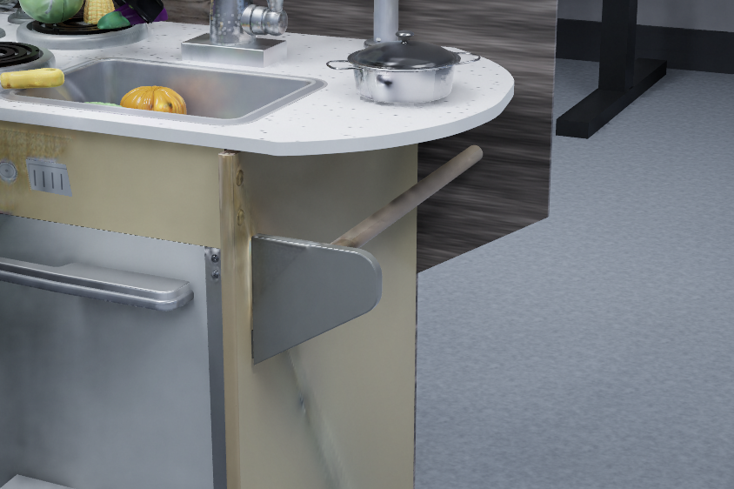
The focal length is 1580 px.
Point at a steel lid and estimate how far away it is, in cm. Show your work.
Position in the image: (410, 60)
Opposite edges: (362, 50), (447, 50)
Size in pixels = 447 - 362 = 85 px
Actual size: about 7.4 cm
Distance = focal length * actual size / size in pixels = 1580 * 7.4 / 85 = 137.6 cm
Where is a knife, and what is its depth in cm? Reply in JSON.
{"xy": [14, 82], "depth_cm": 141.4}
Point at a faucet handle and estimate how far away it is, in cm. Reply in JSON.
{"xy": [274, 24], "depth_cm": 149.5}
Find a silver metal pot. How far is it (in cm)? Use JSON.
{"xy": [441, 84], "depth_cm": 135.7}
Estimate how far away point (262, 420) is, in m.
1.38
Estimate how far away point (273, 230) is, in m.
1.35
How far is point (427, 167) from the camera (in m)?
1.63
